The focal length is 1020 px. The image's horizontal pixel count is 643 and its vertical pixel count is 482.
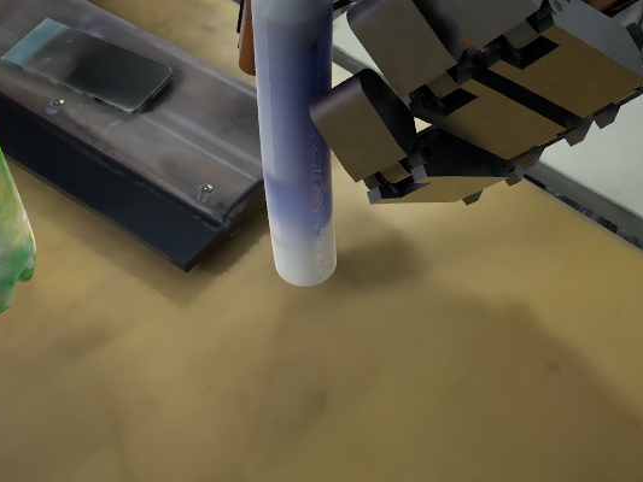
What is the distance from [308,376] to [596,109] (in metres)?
0.19

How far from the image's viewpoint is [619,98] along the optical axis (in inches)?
16.44

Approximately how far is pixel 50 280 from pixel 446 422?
22.6cm

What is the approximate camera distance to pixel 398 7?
1.240ft

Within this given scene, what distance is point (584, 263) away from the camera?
0.55 m

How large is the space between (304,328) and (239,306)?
0.04 meters

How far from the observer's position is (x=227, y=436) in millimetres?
490

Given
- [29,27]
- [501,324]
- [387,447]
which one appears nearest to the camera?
[387,447]

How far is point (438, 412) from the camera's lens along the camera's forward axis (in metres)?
0.49

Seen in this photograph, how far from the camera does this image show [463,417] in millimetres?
492

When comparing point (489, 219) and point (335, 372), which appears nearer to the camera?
point (335, 372)

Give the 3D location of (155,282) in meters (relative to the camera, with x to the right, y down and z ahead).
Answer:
(-0.090, 0.022, 0.549)

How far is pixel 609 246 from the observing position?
55.6 cm

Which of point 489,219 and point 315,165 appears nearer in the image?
point 315,165

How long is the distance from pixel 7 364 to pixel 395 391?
197mm

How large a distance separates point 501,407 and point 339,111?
17.9 cm

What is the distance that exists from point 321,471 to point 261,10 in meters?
0.21

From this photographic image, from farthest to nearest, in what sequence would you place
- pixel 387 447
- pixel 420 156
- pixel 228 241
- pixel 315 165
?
pixel 228 241 > pixel 387 447 > pixel 315 165 > pixel 420 156

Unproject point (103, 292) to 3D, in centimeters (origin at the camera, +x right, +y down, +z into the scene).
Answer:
(-11.7, 2.7, 54.6)

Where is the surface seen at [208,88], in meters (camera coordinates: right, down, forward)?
(-0.068, -0.092, 0.614)

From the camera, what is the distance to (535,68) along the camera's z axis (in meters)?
0.38

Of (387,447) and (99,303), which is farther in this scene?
(99,303)

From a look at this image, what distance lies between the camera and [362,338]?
523 millimetres
